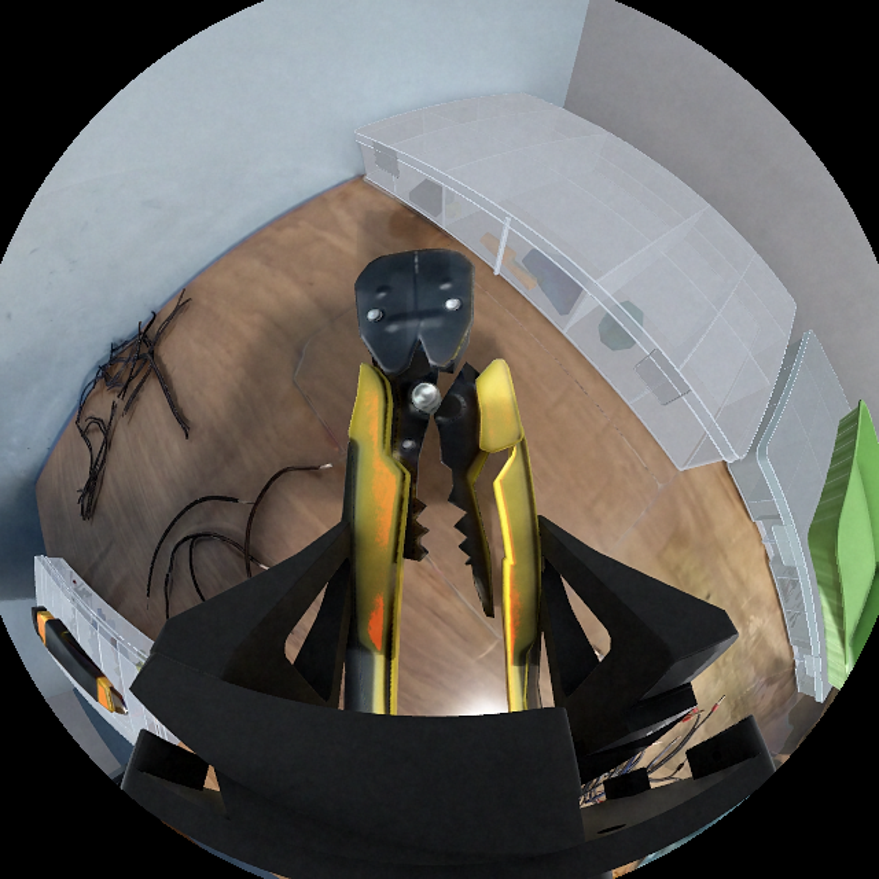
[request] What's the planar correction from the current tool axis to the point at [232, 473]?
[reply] The in-plane displacement from the gripper axis to the point at [232, 473] amounts to 0.128 m left and 0.015 m down.
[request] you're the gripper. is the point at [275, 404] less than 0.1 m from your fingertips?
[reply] nope
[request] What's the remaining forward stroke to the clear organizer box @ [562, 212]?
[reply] 0.107 m or so.
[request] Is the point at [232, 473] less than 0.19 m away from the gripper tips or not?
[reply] yep
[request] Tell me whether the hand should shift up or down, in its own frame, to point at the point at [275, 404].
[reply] For pointing at the point at [275, 404], the required vertical shift in the gripper's frame is up.
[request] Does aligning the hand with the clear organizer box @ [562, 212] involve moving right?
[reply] yep
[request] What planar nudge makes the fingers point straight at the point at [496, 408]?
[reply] Jog 0.017 m right and 0.042 m up.
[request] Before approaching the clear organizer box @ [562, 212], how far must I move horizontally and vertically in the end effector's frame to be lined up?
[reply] The gripper should go 0.071 m right and 0.133 m up.
